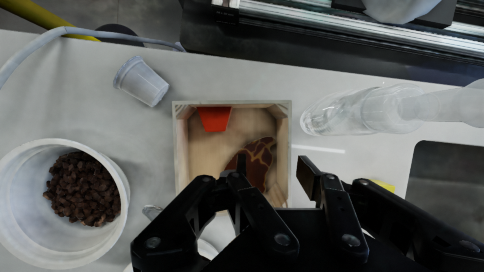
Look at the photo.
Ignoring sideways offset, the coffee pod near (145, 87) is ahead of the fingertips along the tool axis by 7.1 cm.
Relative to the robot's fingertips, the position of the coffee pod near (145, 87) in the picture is higher.
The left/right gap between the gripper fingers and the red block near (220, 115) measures 5.1 cm to the left.
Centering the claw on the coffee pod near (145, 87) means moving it 14.0 cm to the left and 6.5 cm up.
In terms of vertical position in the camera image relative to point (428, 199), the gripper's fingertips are further up.
